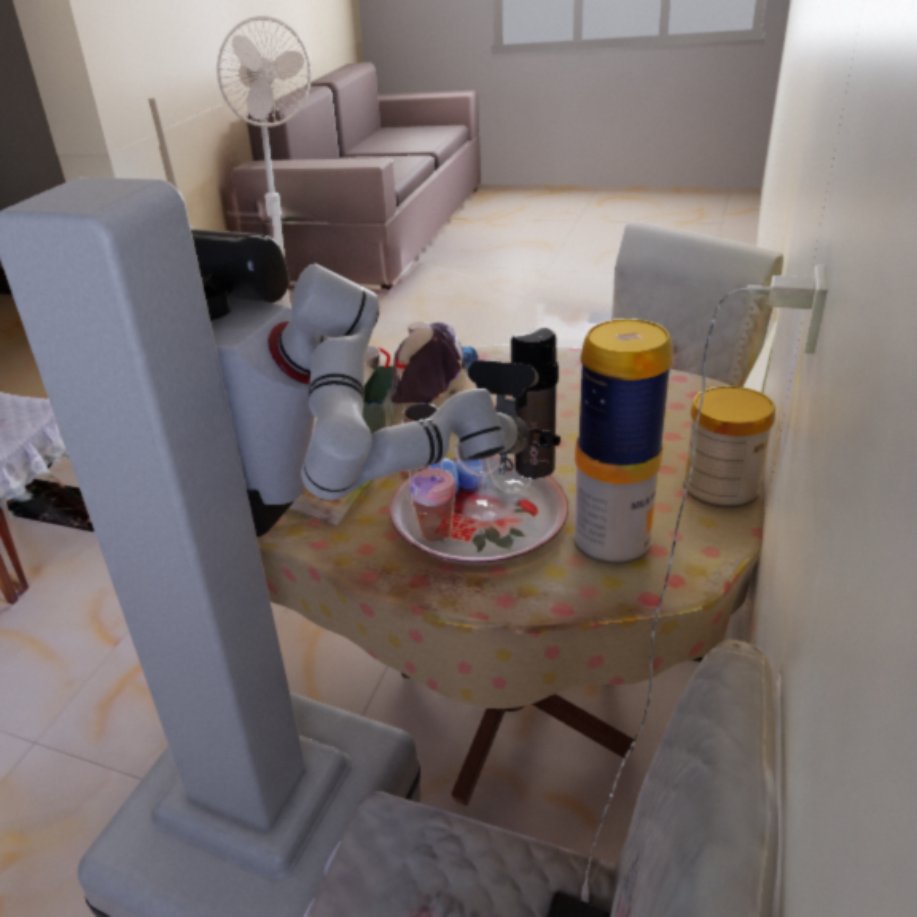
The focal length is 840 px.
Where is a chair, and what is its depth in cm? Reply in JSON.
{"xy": [709, 745], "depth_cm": 85.6}
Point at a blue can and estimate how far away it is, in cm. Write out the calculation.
Location: (623, 425)
Edges: (579, 413), (663, 417)
Apparent size = √((663 - 579)² + (417 - 413)²) = 84 px
True size ≈ 12.1 cm
Depth = focal length × true size / apparent size = 840 × 12.1 / 84 = 121.0 cm
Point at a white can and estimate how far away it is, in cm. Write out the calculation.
Location: (600, 529)
Edges: (574, 513), (652, 520)
Apparent size = √((652 - 574)² + (520 - 513)²) = 78 px
True size ≈ 12.1 cm
Depth = focal length × true size / apparent size = 840 × 12.1 / 78 = 130.3 cm
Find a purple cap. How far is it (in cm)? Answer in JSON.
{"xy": [427, 370], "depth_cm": 170.9}
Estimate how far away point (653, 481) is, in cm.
133.4
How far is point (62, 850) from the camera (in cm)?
194.6
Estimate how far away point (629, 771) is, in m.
1.944
